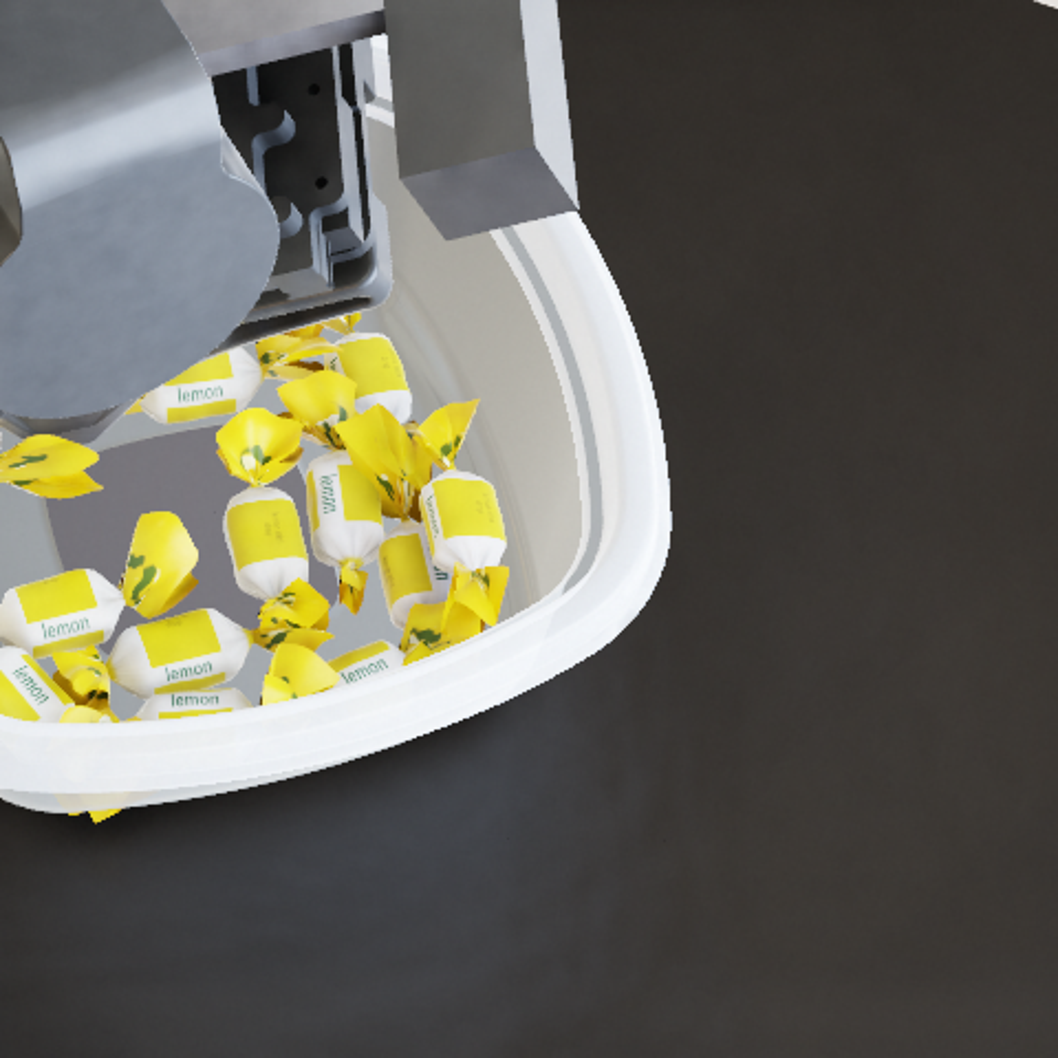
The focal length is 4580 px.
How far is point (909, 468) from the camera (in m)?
0.986
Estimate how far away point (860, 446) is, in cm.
98.8
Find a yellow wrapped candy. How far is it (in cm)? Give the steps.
Position in the image: (267, 452)
Opposite edges: (225, 529), (299, 518)
Size in the image = sqrt((299 - 225)^2 + (529 - 518)^2) = 75 px
Actual size: about 1.5 cm
Depth = focal length * actual size / size in the image = 4580 * 1.5 / 75 = 91.6 cm
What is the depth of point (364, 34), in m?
0.821
